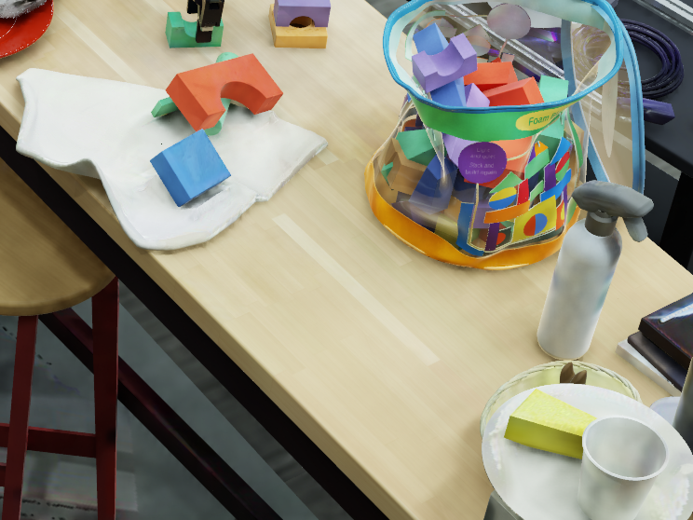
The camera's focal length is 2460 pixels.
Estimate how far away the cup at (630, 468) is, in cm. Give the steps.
Real size ≈ 8.7 cm
Edges: (581, 465), (662, 471)
Size in pixels = sqrt((662 - 581)^2 + (471 - 465)^2) = 81 px
Depth = focal length * real size / size in pixels = 2460 * 8.7 / 81 = 264.2 cm
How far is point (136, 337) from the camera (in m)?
4.427
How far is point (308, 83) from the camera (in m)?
3.432
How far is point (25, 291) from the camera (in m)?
3.506
